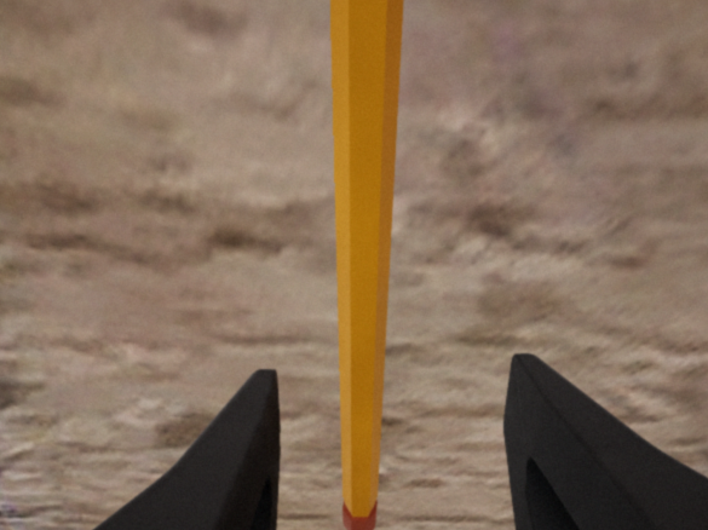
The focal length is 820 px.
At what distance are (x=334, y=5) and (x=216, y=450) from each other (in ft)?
0.16

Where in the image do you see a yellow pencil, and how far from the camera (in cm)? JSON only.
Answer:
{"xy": [363, 327], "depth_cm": 12.4}

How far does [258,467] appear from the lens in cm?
9.5

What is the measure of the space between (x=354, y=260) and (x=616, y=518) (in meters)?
0.05

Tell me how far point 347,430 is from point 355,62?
82 millimetres

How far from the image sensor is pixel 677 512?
0.227ft

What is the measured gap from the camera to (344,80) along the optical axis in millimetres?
89

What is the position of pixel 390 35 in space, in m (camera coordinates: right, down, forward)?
(0.004, -0.024, 0.085)

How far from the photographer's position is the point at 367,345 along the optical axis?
0.418 ft

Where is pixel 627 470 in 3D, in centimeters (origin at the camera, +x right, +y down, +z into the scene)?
(2.6, 1.9, 7.7)

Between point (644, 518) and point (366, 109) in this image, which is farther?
point (366, 109)

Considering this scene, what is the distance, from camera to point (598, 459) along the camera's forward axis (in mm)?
80

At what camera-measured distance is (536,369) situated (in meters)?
0.11

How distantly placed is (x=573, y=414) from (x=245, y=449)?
0.04m

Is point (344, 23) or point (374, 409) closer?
point (344, 23)

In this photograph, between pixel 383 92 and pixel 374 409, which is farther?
pixel 374 409

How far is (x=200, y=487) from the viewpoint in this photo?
79mm

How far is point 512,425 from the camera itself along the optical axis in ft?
0.38
